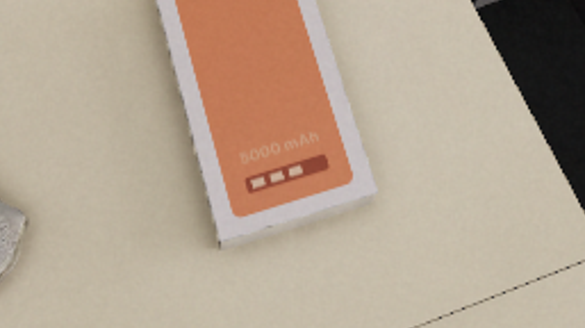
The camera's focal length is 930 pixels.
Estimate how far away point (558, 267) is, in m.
0.573
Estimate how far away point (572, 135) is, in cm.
135.9
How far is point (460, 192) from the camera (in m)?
0.591
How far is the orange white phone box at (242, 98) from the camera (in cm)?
58.9
